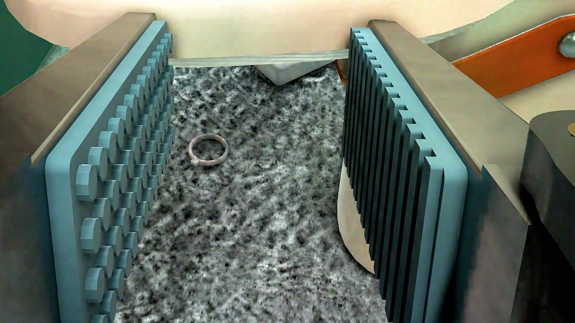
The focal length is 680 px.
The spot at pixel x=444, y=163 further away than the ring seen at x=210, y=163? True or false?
False
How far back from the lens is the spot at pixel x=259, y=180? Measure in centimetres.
33.0 centimetres.
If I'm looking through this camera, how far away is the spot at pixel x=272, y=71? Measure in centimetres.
37.0 centimetres or so.
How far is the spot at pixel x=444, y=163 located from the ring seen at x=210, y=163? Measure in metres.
About 0.279 metres, straight-line.
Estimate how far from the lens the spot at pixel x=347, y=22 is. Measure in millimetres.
Around 111 millimetres.
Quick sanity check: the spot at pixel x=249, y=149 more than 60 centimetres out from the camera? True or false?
False
